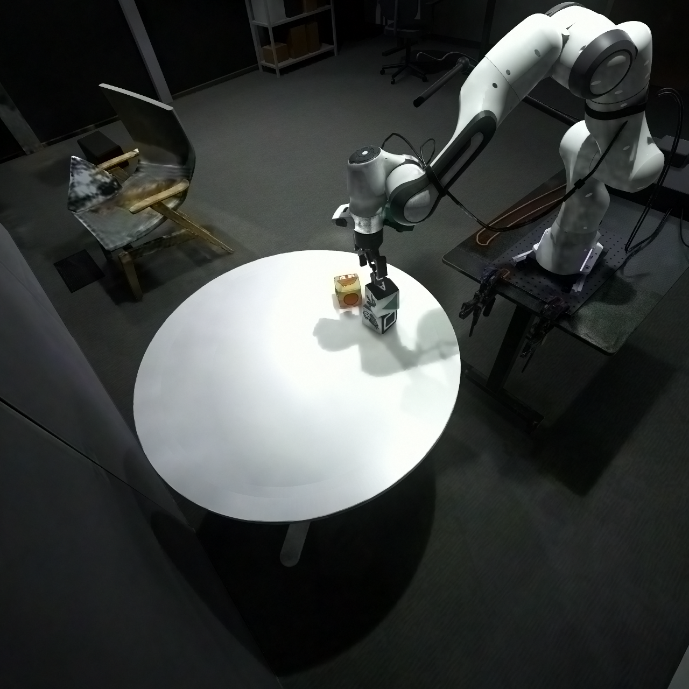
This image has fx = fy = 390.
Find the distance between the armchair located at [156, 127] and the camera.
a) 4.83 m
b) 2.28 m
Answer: b
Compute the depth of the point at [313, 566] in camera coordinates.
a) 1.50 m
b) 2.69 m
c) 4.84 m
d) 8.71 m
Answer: a
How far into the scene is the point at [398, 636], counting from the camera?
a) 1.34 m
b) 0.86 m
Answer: a
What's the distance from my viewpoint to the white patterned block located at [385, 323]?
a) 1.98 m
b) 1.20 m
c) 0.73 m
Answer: b
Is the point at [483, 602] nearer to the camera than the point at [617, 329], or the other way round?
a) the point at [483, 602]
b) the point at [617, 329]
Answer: b
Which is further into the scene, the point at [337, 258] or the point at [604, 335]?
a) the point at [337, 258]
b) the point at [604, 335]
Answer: a
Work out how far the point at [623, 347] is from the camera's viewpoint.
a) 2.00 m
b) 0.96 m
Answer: a
